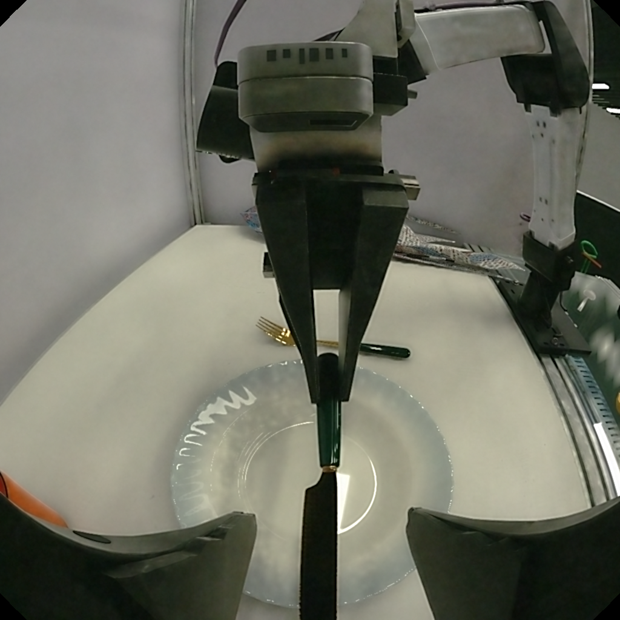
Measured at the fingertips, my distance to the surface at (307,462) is 14 centimetres.
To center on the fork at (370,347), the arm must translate right.
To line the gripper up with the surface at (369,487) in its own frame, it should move 4 centimetres to the right and 9 centimetres down.
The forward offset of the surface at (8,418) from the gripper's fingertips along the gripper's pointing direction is 10 centimetres.
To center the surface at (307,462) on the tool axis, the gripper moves 1 centimetre to the left and 8 centimetres down.
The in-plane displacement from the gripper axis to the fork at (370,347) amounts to 6 centimetres to the right and 2 centimetres down.
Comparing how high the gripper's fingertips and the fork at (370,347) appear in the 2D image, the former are lower.
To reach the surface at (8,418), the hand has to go left.
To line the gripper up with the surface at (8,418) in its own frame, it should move 40 centimetres to the left and 8 centimetres down.
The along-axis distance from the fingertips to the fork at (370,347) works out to 24 centimetres.
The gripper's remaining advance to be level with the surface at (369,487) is 9 centimetres.
